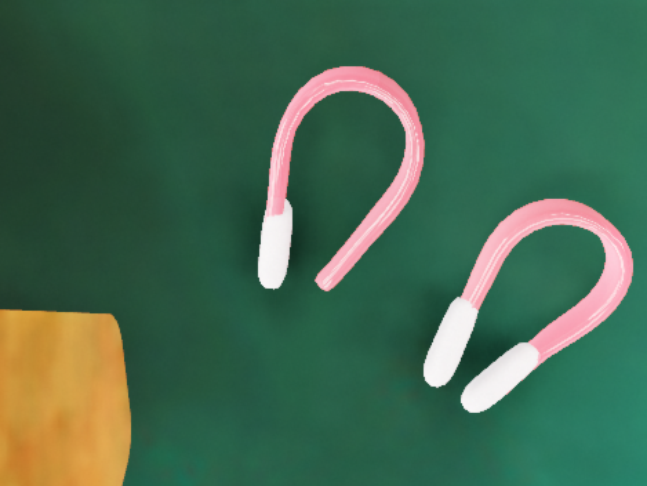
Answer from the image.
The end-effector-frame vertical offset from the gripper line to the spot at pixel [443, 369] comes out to 2.5 centimeters down.
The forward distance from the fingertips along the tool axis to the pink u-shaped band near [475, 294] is 5.6 centimeters.
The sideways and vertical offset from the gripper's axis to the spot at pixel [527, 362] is 2.1 centimeters right and 2.5 centimeters down.
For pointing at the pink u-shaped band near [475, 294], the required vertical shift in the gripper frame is down.
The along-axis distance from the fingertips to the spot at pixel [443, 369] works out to 5.2 centimeters.
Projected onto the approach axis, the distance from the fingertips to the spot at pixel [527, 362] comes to 5.5 centimeters.
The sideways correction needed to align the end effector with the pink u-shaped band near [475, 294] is 1.2 centimeters right.
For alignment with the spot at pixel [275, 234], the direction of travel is left.
